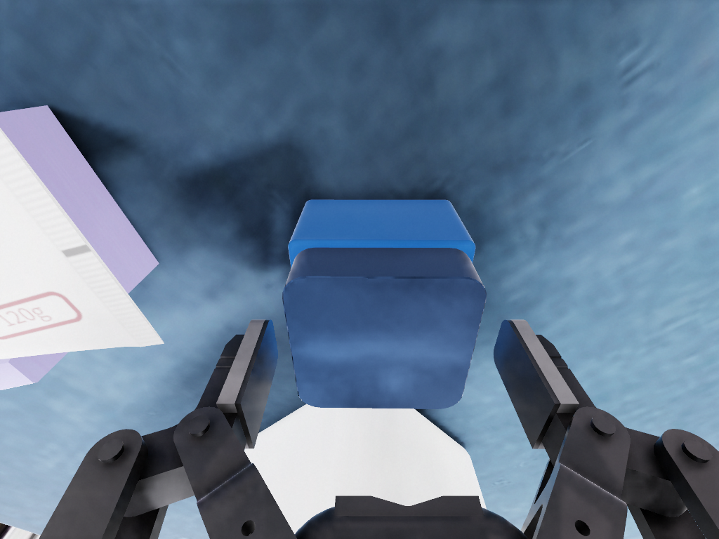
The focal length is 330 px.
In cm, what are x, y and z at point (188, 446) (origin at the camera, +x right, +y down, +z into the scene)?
(-4.1, 4.2, 7.9)

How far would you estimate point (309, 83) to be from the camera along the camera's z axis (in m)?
0.119

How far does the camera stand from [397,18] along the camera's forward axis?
109mm

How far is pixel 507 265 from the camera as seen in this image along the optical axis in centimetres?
15.8

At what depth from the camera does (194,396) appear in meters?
0.214

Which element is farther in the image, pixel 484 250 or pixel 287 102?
pixel 484 250

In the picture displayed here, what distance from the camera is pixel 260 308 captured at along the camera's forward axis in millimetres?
175

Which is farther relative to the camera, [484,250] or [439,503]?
[484,250]

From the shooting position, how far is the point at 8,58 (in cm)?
11.7

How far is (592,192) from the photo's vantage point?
0.456 ft

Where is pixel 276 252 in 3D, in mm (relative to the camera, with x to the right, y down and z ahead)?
(-39, -8, 157)

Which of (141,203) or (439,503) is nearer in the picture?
(439,503)

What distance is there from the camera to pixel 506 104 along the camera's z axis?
0.400ft

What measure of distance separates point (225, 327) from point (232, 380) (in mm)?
93

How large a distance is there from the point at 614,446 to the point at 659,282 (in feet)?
0.406

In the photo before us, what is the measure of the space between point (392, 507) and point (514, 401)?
2.51 inches

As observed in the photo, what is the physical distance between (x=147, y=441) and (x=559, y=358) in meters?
0.123

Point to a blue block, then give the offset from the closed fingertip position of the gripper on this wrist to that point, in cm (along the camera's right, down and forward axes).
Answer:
(370, 295), offset (-0.7, -1.5, -3.4)
